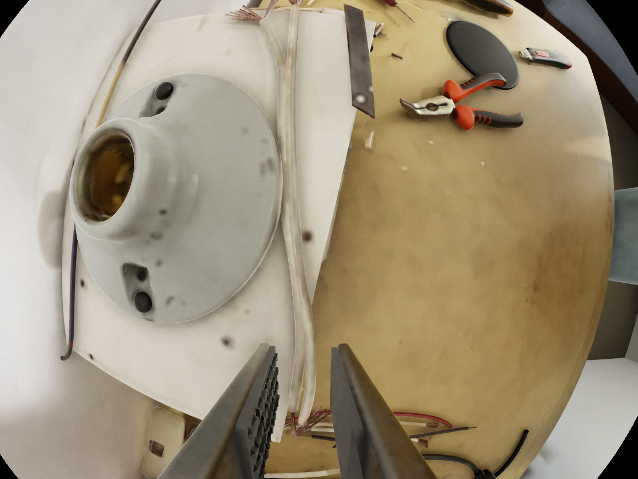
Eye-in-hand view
The grey metal blade seen at (358, 99) is at a depth of 9.6 cm.
The white wire seen at (291, 237) is at a depth of 9.3 cm.
Pixel (192, 45) is at a depth of 9.7 cm.
